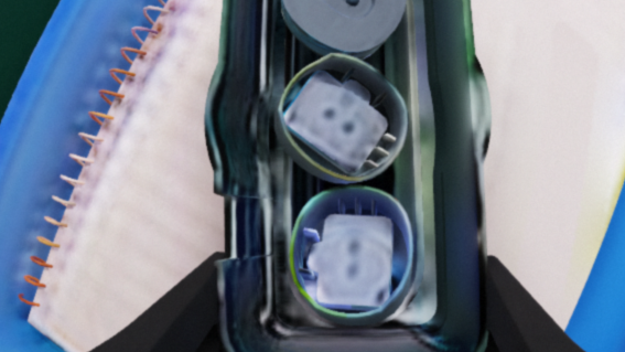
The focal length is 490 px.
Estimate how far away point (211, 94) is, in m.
0.092
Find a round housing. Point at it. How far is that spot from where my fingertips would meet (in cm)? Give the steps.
Where the fingertips would meet: pixel (353, 276), depth ≈ 9.8 cm
Round housing: pixel (365, 243), depth ≈ 10.3 cm
Ahead = object depth - fingertip depth = 10.3 - 9.8 = 0.5 cm
Right of the fingertips ≈ 0.2 cm
Down from the fingertips ≈ -0.6 cm
Distance = √(ahead² + right² + down²) = √(0.5² + 0.2² + (-0.6)²) = 0.8 cm
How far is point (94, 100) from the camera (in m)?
0.139
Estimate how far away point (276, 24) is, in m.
0.115
